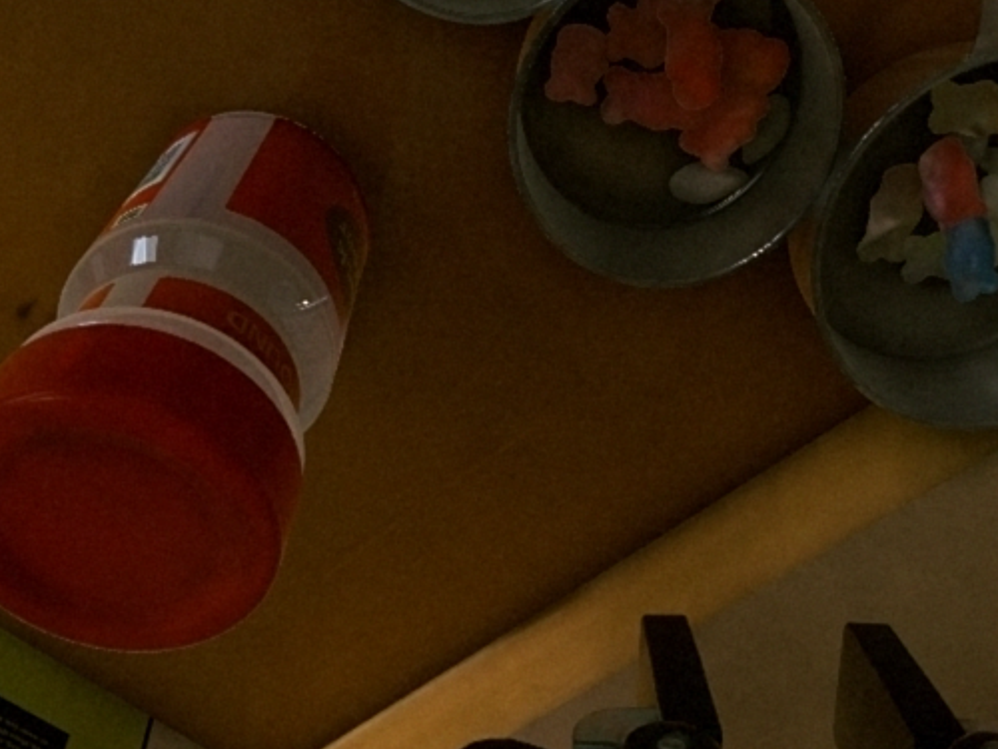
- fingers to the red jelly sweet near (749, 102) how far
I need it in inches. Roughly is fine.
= 5
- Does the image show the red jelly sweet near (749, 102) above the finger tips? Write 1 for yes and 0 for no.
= 1
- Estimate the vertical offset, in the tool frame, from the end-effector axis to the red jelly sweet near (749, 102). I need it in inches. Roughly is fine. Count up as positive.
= 4
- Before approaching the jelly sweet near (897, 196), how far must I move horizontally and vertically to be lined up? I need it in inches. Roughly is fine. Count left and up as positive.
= -2, 3
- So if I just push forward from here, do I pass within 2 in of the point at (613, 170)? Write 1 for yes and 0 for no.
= 0
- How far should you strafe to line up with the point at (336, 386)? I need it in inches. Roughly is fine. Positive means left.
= 4
